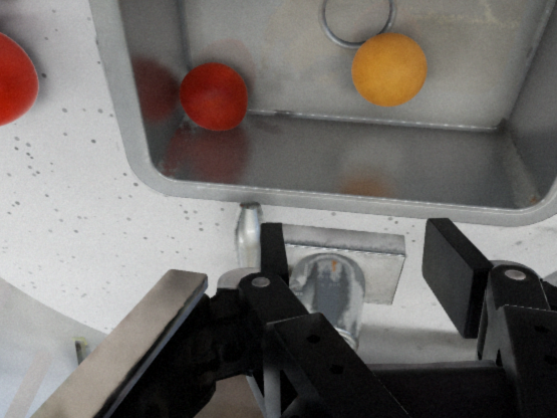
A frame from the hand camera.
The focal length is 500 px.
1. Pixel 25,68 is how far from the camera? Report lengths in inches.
about 9.6 in
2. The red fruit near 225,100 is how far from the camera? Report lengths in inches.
about 11.8 in
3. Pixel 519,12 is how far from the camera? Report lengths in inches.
about 11.0 in
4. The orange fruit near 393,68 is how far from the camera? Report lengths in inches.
about 10.6 in
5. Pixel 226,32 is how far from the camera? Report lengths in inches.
about 12.0 in
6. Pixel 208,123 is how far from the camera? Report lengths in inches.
about 12.2 in
